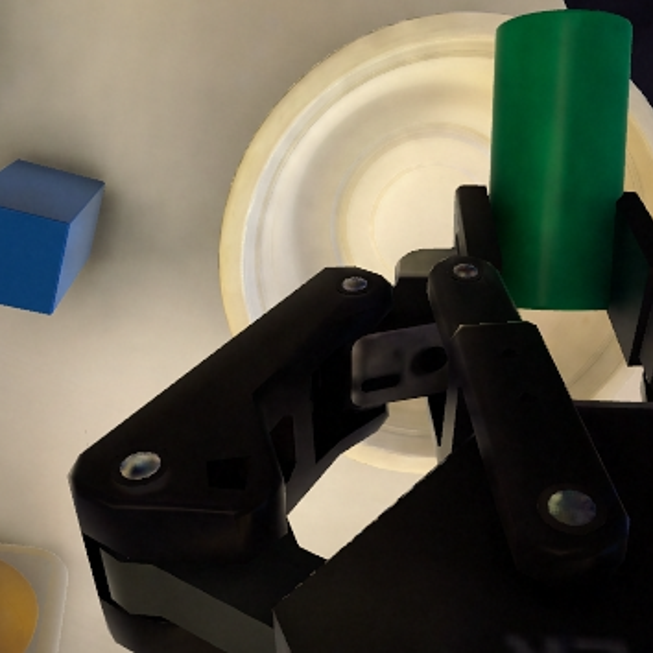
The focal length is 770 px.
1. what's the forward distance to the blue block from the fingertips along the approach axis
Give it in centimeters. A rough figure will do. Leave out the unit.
4
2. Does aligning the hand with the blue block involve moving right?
No
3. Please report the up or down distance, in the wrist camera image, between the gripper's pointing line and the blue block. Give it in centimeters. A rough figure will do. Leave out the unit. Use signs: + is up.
-2
